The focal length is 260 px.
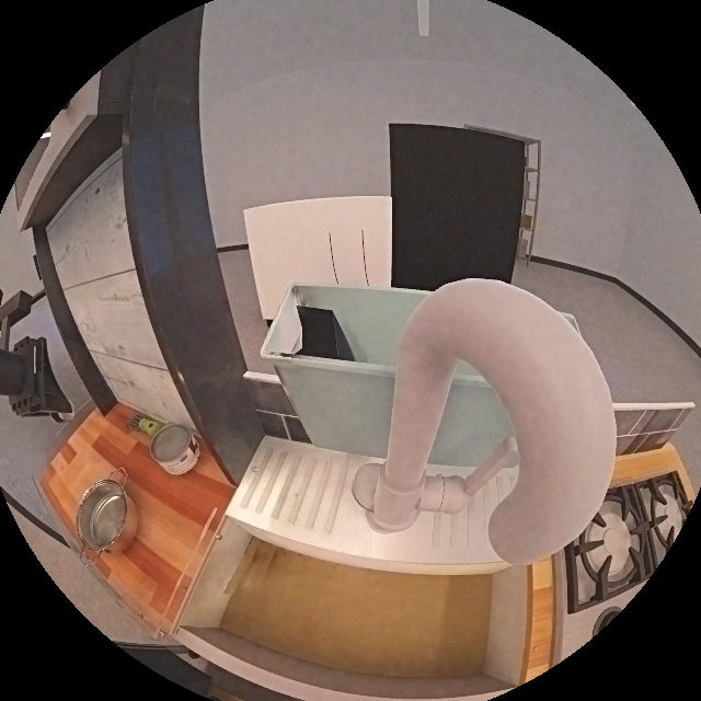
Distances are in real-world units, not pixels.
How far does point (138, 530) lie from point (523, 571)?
419 mm

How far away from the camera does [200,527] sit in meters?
0.196

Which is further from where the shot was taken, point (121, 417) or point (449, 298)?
point (121, 417)

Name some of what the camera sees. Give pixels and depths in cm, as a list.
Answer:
- tap spout (536, 374): 4.2 cm
- can (186, 466): 24.8 cm
- silver metal pot (110, 502): 19.0 cm
- tap lever (458, 490): 16.6 cm

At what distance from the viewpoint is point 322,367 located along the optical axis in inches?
5.76

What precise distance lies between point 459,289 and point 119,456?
450mm

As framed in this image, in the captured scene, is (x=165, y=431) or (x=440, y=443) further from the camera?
(x=165, y=431)

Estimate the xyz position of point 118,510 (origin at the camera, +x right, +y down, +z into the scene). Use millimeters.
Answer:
(-288, 200, 184)

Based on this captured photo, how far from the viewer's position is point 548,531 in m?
0.037

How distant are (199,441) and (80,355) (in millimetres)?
274

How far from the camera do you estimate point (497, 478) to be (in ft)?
0.765

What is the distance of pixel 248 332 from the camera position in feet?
5.240

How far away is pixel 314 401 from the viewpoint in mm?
177

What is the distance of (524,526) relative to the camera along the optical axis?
43mm

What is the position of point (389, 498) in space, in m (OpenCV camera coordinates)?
(0.028, 0.107, 0.165)

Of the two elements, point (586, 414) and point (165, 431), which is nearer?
point (586, 414)

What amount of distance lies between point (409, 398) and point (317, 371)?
0.065 metres

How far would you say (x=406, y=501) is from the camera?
0.530ft
